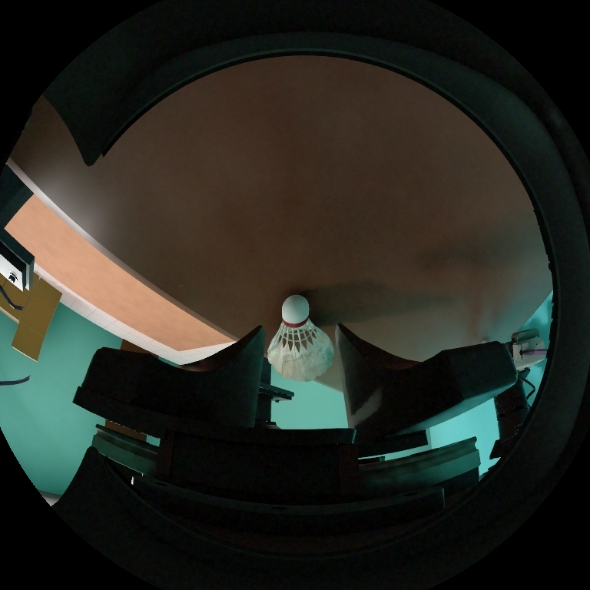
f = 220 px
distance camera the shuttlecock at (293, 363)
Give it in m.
Roughly 0.188m.

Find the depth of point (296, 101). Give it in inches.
Estimated at 2.7in.

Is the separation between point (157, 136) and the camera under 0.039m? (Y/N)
N.

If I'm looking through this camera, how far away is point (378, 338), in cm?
The camera is 27.1cm from point (378, 338).

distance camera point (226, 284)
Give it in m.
0.173m from the camera.

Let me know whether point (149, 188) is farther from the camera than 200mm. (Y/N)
N.

